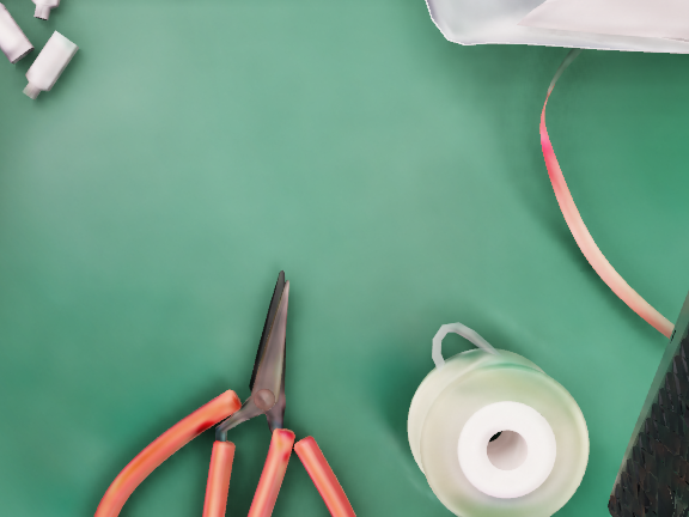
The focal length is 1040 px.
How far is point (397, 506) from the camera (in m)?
0.319
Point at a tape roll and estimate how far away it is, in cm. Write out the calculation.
Location: (535, 432)
Edge pixels: (413, 395), (580, 483)
Span in pixels = √((580 - 413)² + (483 - 395)²) = 189 px
Physical span ≈ 5.2 cm
Distance = focal length × physical span / span in pixels = 1040 × 5.2 / 189 = 28.6 cm
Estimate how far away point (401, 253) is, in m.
0.314
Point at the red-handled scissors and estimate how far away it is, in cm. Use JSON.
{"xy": [266, 368], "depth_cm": 31.1}
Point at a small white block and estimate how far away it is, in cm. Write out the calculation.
Location: (59, 60)
Edge pixels: (28, 96), (66, 39)
Span in pixels = √((66 - 28)² + (96 - 39)²) = 69 px
Physical span ≈ 2.0 cm
Distance = focal length × physical span / span in pixels = 1040 × 2.0 / 69 = 30.1 cm
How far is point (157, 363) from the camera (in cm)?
31.8
